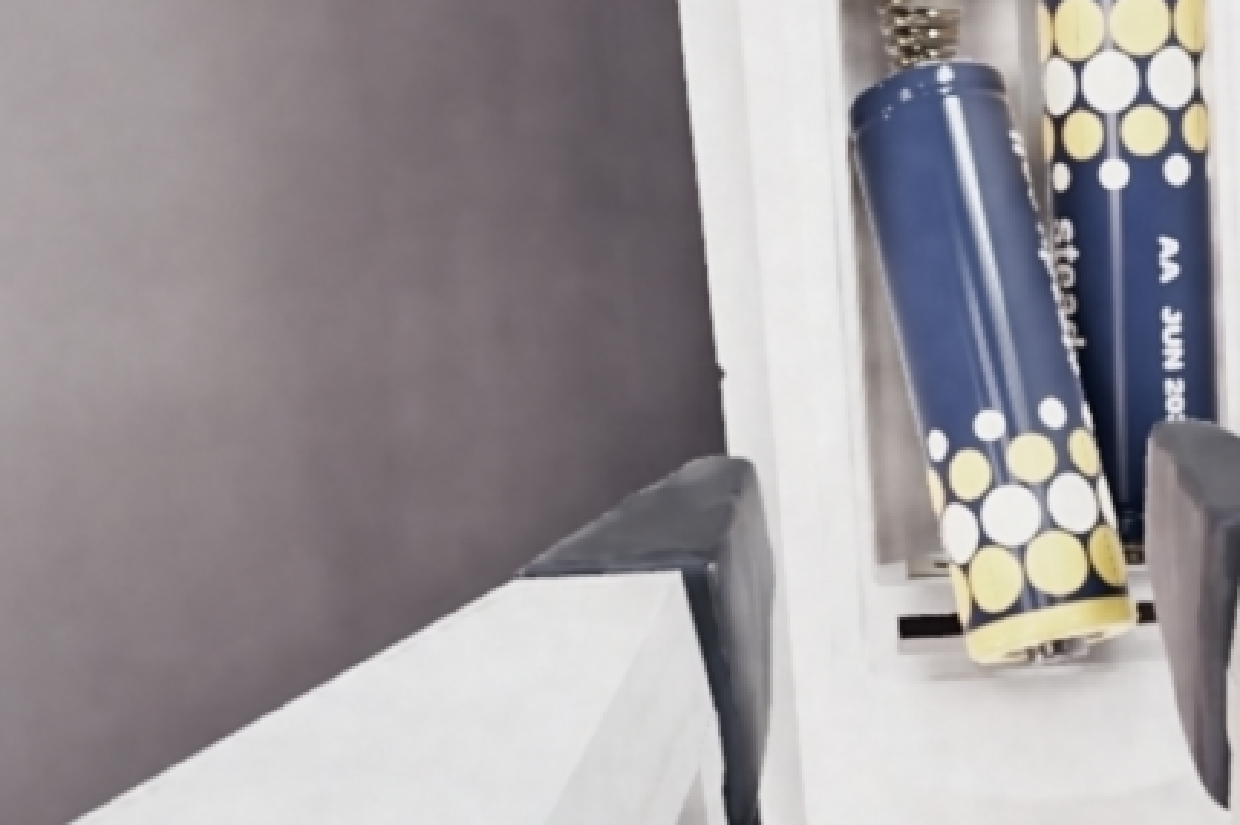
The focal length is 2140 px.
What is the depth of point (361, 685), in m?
0.119
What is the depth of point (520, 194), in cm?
19.9
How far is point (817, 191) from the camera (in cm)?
17.9
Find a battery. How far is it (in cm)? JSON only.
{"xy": [1025, 555], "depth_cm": 17.1}
